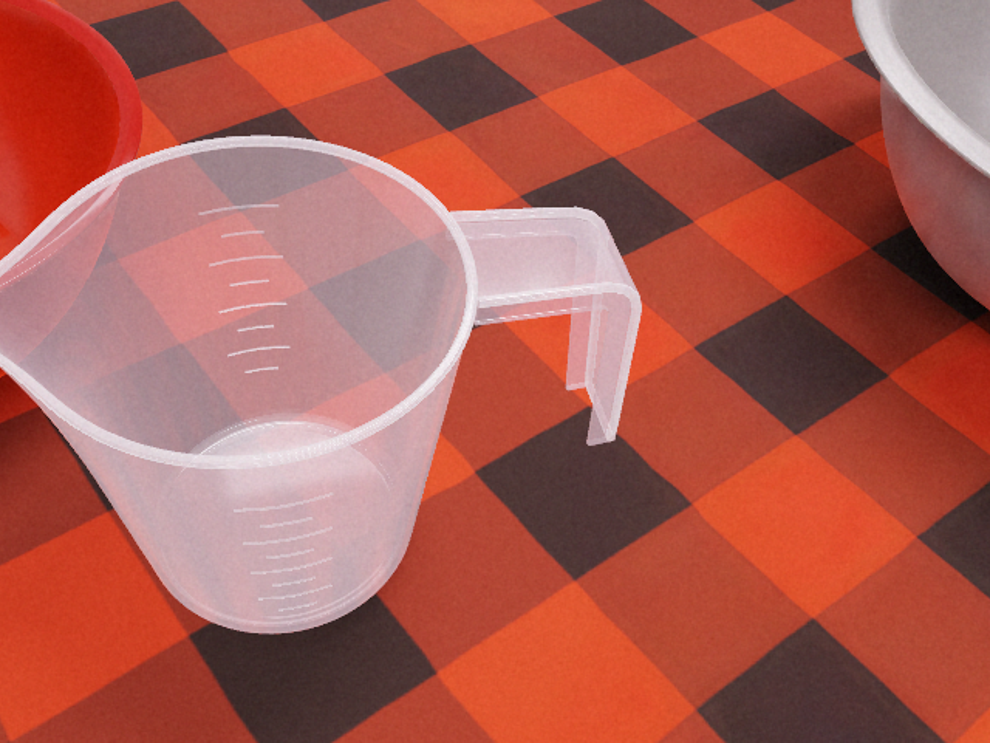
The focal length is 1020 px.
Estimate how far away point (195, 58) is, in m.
0.374
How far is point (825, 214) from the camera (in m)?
0.347
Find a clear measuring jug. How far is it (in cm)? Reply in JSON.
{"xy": [249, 477], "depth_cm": 16.8}
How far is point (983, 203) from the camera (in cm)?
26.8
